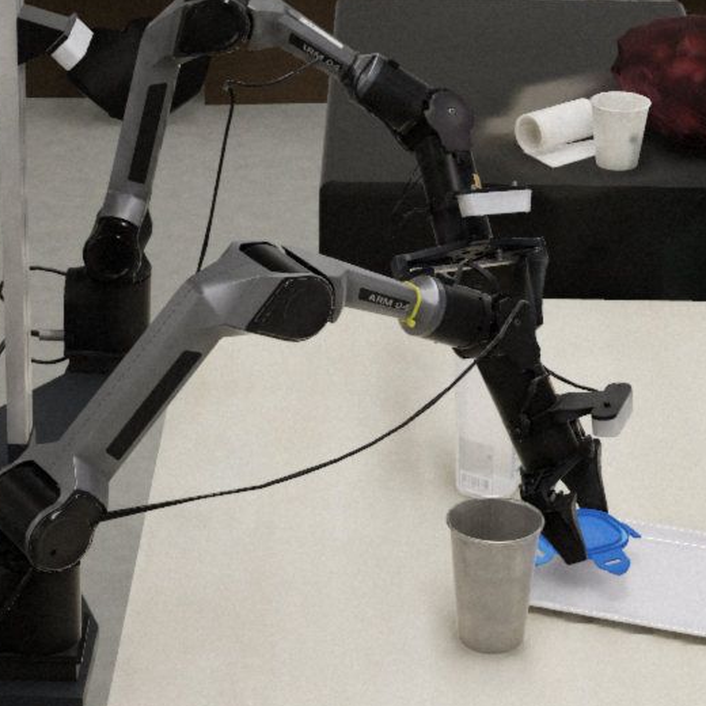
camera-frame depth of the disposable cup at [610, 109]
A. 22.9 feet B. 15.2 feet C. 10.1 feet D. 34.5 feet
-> C
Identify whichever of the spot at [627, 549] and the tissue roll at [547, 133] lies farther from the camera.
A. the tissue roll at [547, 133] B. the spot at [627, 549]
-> A
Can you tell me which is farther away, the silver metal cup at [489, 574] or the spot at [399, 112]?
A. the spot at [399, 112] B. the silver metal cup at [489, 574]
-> A
